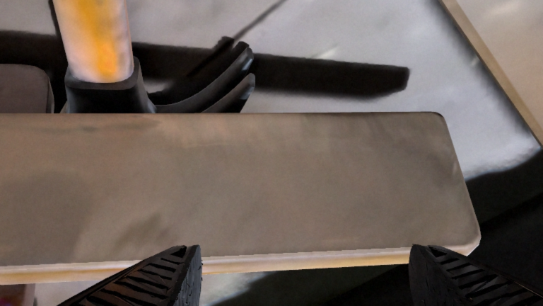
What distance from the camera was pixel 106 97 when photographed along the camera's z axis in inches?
9.05

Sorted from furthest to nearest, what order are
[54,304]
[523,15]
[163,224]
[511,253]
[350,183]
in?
[54,304], [511,253], [350,183], [163,224], [523,15]

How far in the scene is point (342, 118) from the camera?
235mm

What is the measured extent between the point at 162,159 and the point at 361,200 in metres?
0.075

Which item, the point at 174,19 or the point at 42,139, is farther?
the point at 174,19

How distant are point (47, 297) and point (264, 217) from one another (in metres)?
0.228

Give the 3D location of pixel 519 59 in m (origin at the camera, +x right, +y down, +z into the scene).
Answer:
(0.054, -0.020, 0.126)

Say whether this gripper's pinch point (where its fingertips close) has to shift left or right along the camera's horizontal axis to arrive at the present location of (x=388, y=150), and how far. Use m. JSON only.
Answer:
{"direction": "right", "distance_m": 0.038}

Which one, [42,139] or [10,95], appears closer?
[42,139]

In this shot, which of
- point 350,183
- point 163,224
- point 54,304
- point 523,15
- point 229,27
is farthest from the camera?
point 54,304

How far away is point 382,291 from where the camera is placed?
1.189 ft

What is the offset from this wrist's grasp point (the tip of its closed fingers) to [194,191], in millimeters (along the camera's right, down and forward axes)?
(-35, -9, 74)

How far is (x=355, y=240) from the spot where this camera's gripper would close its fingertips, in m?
0.077

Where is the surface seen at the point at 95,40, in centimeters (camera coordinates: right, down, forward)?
(-6.4, -4.1, 21.4)

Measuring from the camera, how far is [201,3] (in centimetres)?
23.4

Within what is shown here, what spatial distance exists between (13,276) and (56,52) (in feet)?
0.338

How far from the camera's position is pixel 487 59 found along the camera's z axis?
12.6cm

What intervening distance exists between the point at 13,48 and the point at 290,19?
117mm

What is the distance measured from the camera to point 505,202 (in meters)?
0.327

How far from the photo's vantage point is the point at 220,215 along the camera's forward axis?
20.3 centimetres

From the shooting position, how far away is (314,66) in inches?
10.16

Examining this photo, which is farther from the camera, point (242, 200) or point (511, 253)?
point (511, 253)

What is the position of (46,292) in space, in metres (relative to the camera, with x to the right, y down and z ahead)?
(-0.142, 0.088, 0.368)

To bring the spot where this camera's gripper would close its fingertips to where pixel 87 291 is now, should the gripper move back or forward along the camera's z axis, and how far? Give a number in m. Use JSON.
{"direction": "back", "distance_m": 0.028}

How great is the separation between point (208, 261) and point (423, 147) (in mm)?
98

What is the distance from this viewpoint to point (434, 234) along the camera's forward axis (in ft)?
0.698

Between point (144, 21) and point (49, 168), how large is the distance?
74 mm
